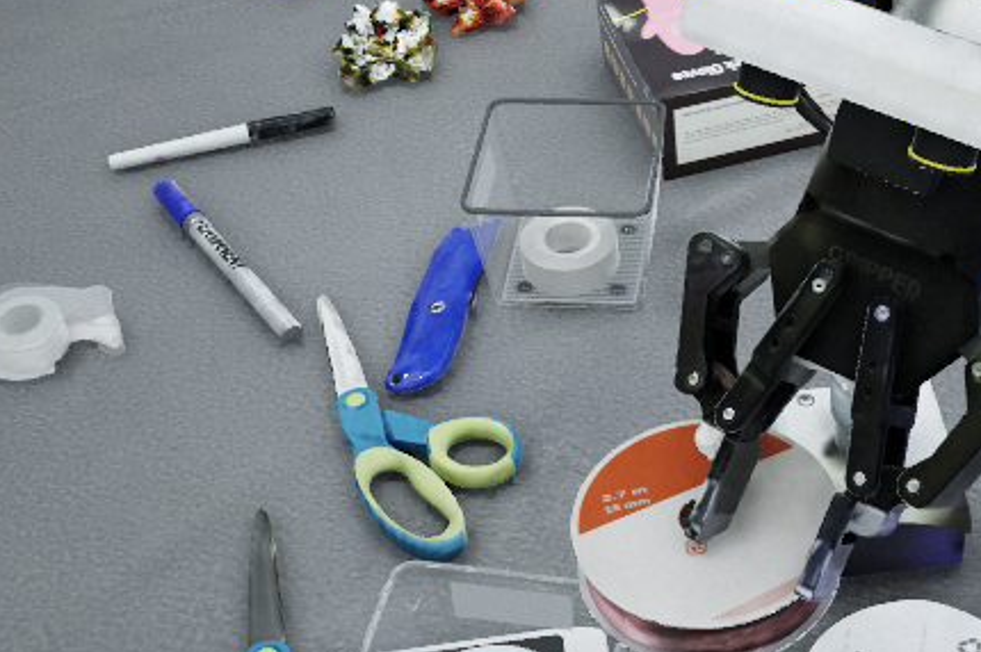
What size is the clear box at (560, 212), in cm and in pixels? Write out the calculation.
Real size ≈ 11.7 cm
Edges: (556, 307), (566, 98)
Size in the image = sqrt((566 - 556)^2 + (307 - 98)^2) = 209 px
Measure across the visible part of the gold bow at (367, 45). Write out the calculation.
Real size ≈ 6.4 cm
Edges: (330, 52), (428, 35)
Size in the image = sqrt((428 - 330)^2 + (52 - 35)^2) = 99 px
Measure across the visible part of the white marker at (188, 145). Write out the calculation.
Real size ≈ 8.5 cm
Edges: (109, 163), (248, 132)
Size in the image = sqrt((248 - 109)^2 + (163 - 132)^2) = 142 px
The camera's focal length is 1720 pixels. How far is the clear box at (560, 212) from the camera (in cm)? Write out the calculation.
Depth = focal length * real size / size in the image = 1720 * 11.7 / 209 = 96.3 cm
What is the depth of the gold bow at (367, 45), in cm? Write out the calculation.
Depth = focal length * real size / size in the image = 1720 * 6.4 / 99 = 111.2 cm
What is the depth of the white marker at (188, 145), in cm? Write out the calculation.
Depth = focal length * real size / size in the image = 1720 * 8.5 / 142 = 103.0 cm
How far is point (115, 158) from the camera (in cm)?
105.2
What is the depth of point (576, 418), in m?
0.880
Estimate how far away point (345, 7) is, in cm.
118.2
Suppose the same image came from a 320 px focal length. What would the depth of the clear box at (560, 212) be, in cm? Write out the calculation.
Depth = focal length * real size / size in the image = 320 * 11.7 / 209 = 17.9 cm
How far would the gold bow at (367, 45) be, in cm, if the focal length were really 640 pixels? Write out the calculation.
Depth = focal length * real size / size in the image = 640 * 6.4 / 99 = 41.4 cm
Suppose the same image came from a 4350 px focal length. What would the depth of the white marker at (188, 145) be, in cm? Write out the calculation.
Depth = focal length * real size / size in the image = 4350 * 8.5 / 142 = 260.4 cm
